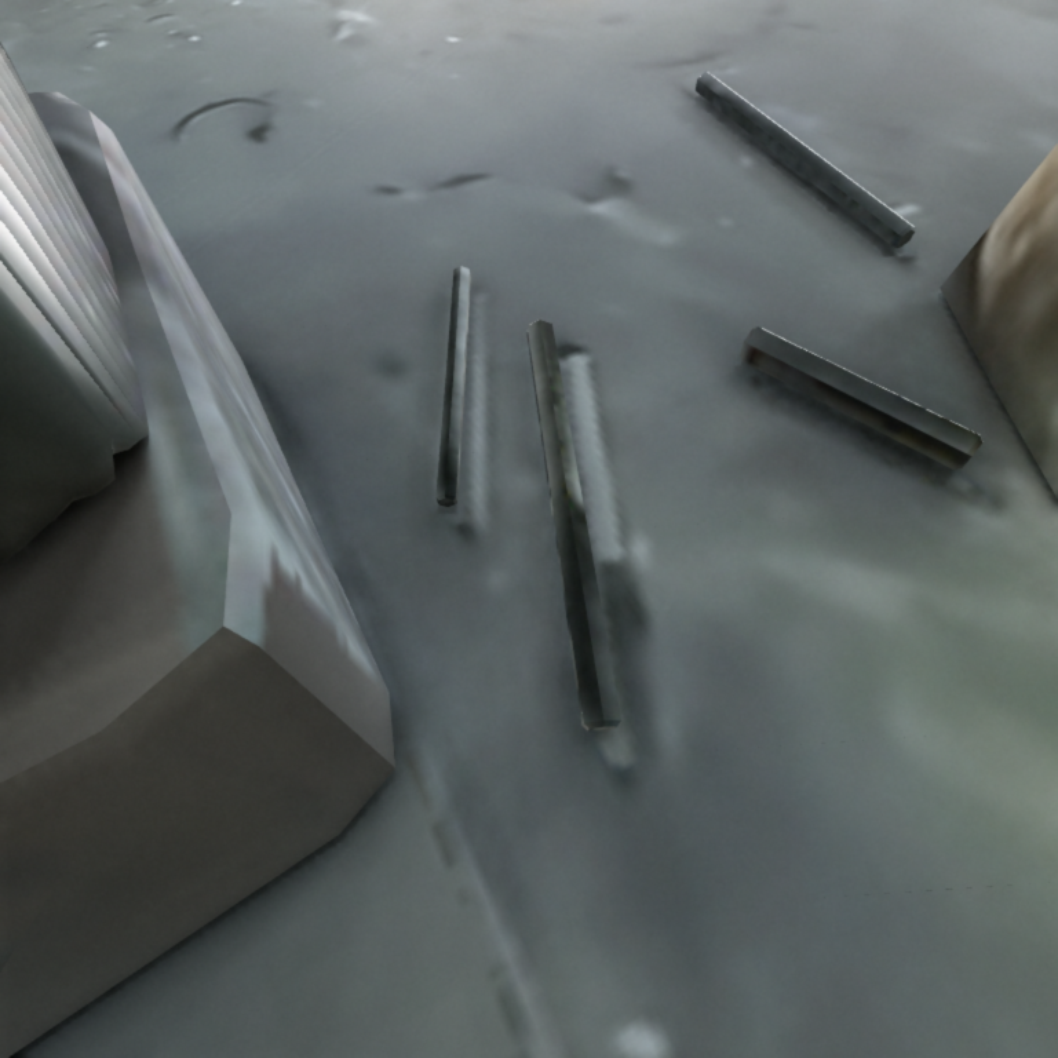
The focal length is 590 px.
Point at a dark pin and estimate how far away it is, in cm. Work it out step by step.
Position in the image: (937, 433)
Edge pixels: (744, 341), (972, 455)
Span in pixels = sqrt((972 - 744)^2 + (455 - 341)^2) = 255 px
Actual span ≈ 4.1 cm
Depth = focal length * actual span / span in pixels = 590 * 4.1 / 255 = 9.5 cm
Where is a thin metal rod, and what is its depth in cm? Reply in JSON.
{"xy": [444, 471], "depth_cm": 10.0}
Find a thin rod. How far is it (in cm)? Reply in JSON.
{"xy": [810, 171], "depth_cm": 14.1}
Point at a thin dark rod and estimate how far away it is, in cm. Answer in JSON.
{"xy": [551, 404], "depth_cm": 10.3}
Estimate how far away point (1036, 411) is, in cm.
10.2
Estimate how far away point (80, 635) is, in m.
0.039
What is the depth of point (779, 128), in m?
0.147
